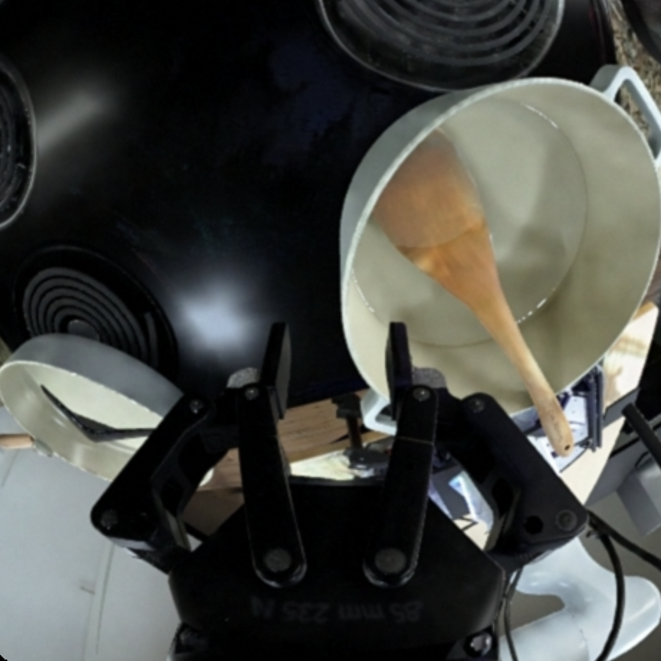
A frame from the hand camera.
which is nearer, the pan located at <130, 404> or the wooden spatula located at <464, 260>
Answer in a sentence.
Of the two, the pan located at <130, 404> and the wooden spatula located at <464, 260>, the one nearest the camera is the wooden spatula.
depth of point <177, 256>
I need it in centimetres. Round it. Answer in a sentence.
The photo places point <177, 256> at a depth of 28 cm.
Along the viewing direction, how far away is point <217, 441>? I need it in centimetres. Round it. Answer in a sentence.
Seen from the camera, point <217, 441> lies at a depth of 12 cm.
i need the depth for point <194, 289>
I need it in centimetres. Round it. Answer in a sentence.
In this image, the depth of point <194, 289> is roughly 30 cm.
